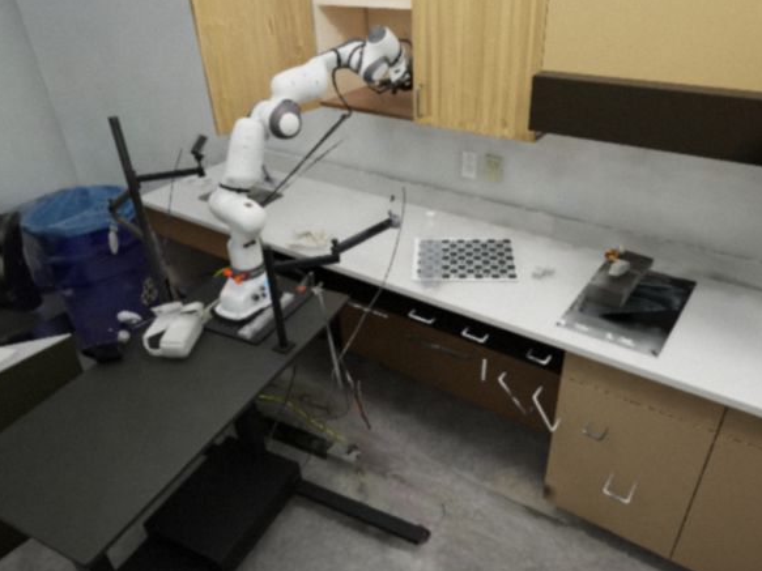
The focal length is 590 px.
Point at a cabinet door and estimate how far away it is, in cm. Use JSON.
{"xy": [475, 28], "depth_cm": 180.3}
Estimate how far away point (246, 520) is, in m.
2.124
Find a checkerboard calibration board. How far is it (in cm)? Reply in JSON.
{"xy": [484, 259], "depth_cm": 223.6}
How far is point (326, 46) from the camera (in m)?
2.247
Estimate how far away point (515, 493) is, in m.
2.404
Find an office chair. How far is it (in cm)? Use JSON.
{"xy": [5, 229], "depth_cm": 268.6}
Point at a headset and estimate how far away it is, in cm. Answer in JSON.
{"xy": [177, 342], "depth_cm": 188.7}
